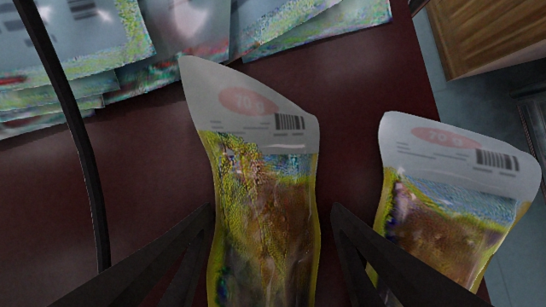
closest to cam between the black cable at pixel (35,34) and the yellow snack packet at pixel (283,249)? Answer in a sentence. That's the black cable.
How far is pixel (359,118) from where the picture was taken? Answer in a sentence. It's about 11.0 centimetres away.
Depth reading at pixel (388,111)? Tell me briefly. Looks like 11.0 centimetres.
depth of pixel (427,56)
Answer in a sentence. It's 88.0 centimetres away.
Is pixel (363,203) more distant from the camera than 6.6 centimetres? Yes.
Where along the depth axis is pixel (490,154), counting from the camera? Answer in a sentence. I'd estimate 9.7 centimetres.
